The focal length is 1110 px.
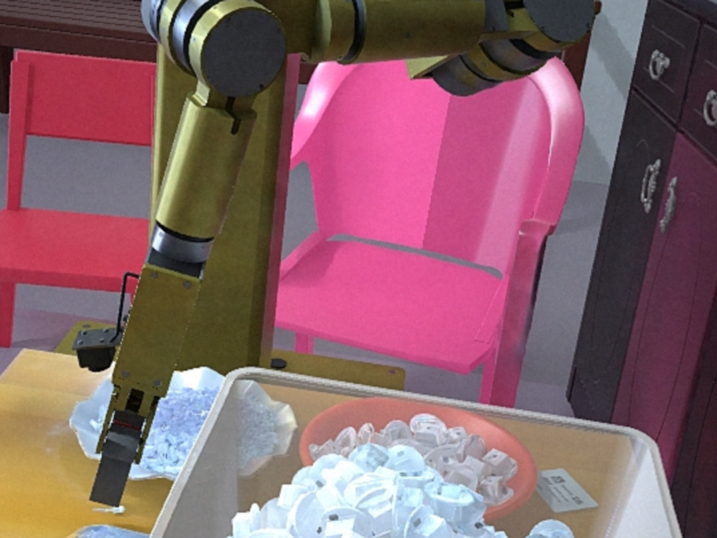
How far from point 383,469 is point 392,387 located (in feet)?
2.75

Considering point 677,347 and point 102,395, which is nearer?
point 102,395

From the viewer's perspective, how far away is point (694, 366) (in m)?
1.53

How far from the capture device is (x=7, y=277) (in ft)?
5.86

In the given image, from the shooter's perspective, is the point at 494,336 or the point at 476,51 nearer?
the point at 476,51

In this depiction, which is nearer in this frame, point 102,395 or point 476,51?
point 476,51

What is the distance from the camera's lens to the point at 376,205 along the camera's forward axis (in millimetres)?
2027

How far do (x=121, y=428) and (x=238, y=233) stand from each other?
18.47 inches

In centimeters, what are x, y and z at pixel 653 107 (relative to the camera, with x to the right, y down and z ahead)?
(48.5, -26.5, 186.4)

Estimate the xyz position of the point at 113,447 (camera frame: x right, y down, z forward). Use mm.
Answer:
(-176, 128, 789)

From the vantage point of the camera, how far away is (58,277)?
1.79 meters

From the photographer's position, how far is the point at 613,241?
2.00 m

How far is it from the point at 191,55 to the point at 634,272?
1279 mm

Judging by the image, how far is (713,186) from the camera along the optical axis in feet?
5.02

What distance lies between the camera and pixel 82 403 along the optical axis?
0.96 metres

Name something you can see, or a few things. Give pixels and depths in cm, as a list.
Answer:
- red chair (123, 101): 198.4 cm

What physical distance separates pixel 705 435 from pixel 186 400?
778mm

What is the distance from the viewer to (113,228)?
1.99 metres
